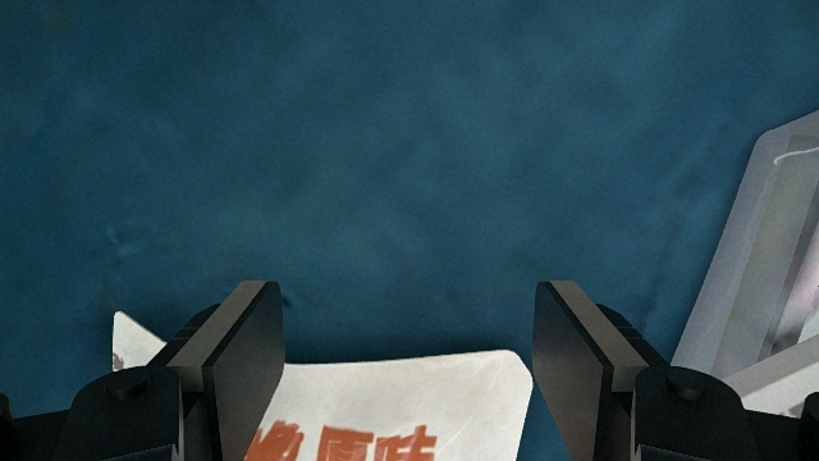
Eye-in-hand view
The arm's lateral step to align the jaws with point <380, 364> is 0.8 centimeters to the left.
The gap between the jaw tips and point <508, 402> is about 5.6 centimeters.
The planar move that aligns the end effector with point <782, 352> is 9.3 centimeters to the right and 1.5 centimeters down.
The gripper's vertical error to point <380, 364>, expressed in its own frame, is 2.7 centimeters down.
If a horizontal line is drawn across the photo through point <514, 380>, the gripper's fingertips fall above it.
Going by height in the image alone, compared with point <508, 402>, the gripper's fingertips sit higher.
